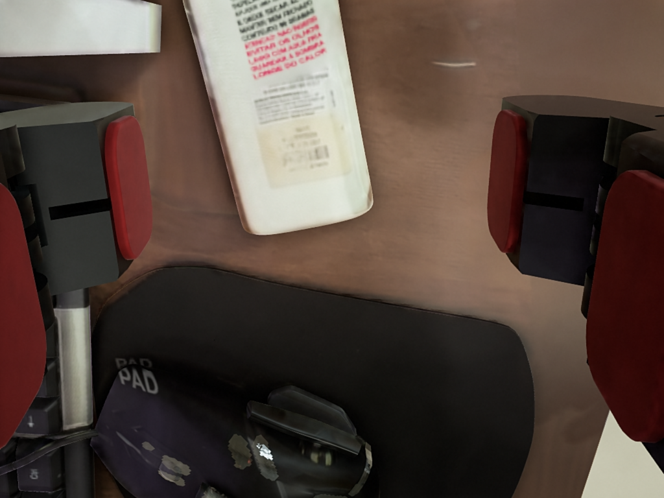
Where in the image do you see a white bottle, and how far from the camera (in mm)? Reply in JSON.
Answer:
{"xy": [249, 49], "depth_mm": 185}

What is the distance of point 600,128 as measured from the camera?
0.118m

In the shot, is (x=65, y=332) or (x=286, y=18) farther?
(x=65, y=332)

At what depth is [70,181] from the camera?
12.5 cm

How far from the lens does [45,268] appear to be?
0.416 ft

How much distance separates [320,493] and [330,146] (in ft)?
0.462

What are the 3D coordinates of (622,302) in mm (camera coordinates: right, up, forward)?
(41, -7, 80)

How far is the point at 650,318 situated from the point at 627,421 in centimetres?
1.6

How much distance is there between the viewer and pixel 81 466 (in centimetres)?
25.8

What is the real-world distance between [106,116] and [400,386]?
6.94 inches

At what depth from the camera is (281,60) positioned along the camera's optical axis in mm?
186

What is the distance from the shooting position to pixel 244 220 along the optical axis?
21.0 cm

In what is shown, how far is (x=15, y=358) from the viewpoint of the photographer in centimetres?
8.2

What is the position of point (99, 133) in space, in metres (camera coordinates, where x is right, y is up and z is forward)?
(-0.052, 0.026, 0.126)

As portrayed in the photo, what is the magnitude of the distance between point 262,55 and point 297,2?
20 mm

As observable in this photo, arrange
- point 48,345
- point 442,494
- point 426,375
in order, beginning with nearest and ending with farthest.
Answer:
point 48,345, point 426,375, point 442,494

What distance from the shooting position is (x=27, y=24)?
11.6cm

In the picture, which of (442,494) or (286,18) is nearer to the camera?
(286,18)
